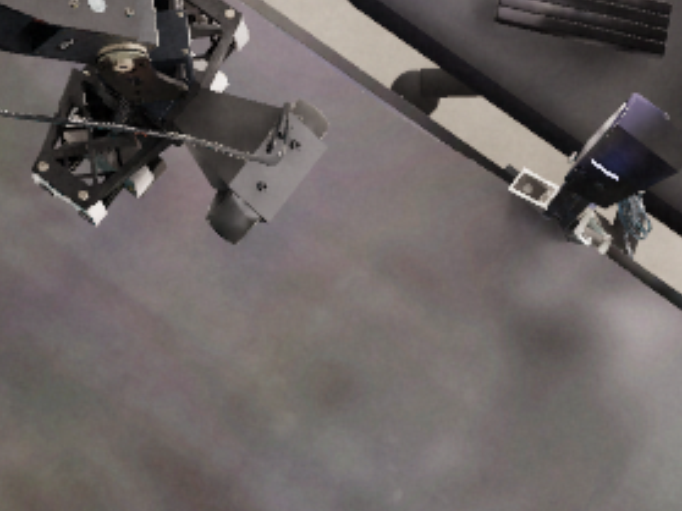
Work out how far point column 651, row 438 is from the camera's viewpoint.
[A] 2.51 m
[B] 1.28 m
B
Find the distance between point column 343, row 277 and the camera.
[A] 1.28 m
[B] 2.19 m
A
Point column 343, row 277 is how far from point column 309, row 79?
[A] 0.14 m
[B] 0.09 m
A
How far off is point column 309, row 79 from whoever took this picture?
[A] 0.88 m
[B] 1.31 m
B
Range to point column 81, row 426?
[A] 0.42 m
[B] 1.24 m
[C] 0.87 m
[D] 0.60 m
B
If I'm looking through this camera, how far away is point column 23, row 289?
[A] 1.26 m
[B] 0.17 m
[C] 0.64 m
[D] 0.33 m
A
For this image, determine the depth of point column 245, row 465.
[A] 2.66 m
[B] 5.65 m
[C] 12.03 m
[D] 1.25 m
D
what's the real distance point column 245, row 465 to point column 81, row 426
[A] 0.37 m
[B] 0.06 m
[C] 0.20 m
[D] 0.11 m
D
